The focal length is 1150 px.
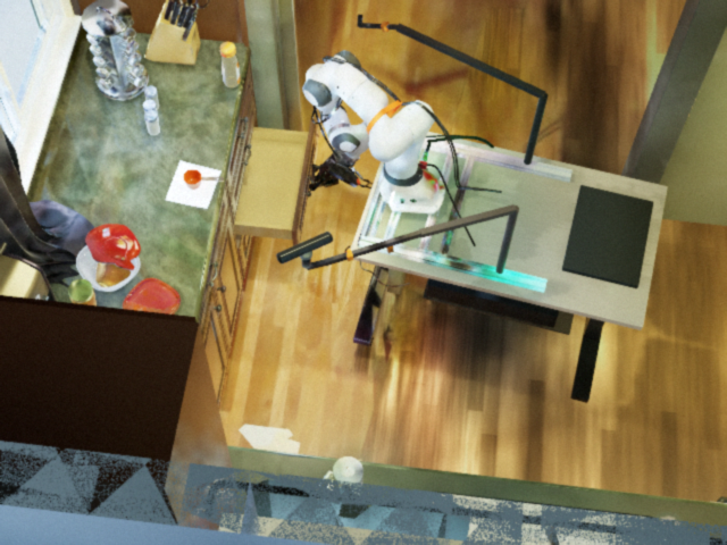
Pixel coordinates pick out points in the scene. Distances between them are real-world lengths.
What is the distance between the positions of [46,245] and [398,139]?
45.69 inches

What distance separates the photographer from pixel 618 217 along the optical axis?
399.0 cm

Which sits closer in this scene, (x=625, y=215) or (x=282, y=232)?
(x=625, y=215)

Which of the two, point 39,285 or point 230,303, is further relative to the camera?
point 230,303

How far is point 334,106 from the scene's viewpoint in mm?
3995

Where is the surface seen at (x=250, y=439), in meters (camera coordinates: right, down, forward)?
(-0.429, 0.635, 4.365)

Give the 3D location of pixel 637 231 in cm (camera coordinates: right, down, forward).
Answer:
(94.4, -14.3, 396.3)

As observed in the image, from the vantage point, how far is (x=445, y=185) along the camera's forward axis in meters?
3.902

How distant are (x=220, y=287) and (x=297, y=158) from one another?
2.456 feet

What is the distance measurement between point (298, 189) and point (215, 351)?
71.3cm

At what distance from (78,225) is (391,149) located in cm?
104.8

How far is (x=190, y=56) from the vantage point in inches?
159.99

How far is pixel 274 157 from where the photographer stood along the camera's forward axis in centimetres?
450.4

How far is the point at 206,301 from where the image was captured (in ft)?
12.522

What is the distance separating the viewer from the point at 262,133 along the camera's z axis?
450.3 centimetres

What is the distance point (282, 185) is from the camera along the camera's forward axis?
14.560 ft

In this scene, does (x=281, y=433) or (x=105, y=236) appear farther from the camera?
(x=281, y=433)
